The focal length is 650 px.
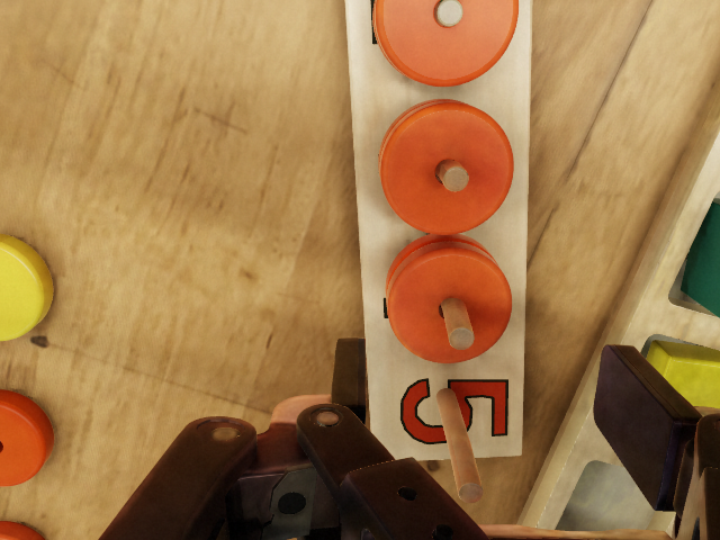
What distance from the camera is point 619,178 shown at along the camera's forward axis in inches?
8.47

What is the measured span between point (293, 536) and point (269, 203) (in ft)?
0.404

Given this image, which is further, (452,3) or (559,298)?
(559,298)

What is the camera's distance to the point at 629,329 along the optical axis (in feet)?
0.709

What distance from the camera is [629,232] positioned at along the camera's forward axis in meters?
0.221

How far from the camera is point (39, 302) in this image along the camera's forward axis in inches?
8.44

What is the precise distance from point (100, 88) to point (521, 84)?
130mm

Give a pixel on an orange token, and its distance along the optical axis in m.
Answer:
(414, 278), 0.189 m

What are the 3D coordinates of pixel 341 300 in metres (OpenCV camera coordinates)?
(-0.007, 0.011, 0.227)

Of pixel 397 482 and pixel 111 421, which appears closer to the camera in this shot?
pixel 397 482

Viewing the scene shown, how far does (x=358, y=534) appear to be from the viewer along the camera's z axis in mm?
95

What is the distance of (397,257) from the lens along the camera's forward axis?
0.671 ft

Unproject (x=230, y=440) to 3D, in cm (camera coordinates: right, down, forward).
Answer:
(-2.2, 2.9, 11.0)

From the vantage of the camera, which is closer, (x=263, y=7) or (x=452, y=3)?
(x=452, y=3)

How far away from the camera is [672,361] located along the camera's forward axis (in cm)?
21.4

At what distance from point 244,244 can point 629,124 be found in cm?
13.1

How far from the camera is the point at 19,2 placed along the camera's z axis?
19.5 centimetres

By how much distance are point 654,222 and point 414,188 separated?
0.296ft

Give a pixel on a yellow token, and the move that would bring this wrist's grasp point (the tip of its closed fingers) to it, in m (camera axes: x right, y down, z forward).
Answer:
[11, 316], offset (-0.147, -0.010, 0.045)
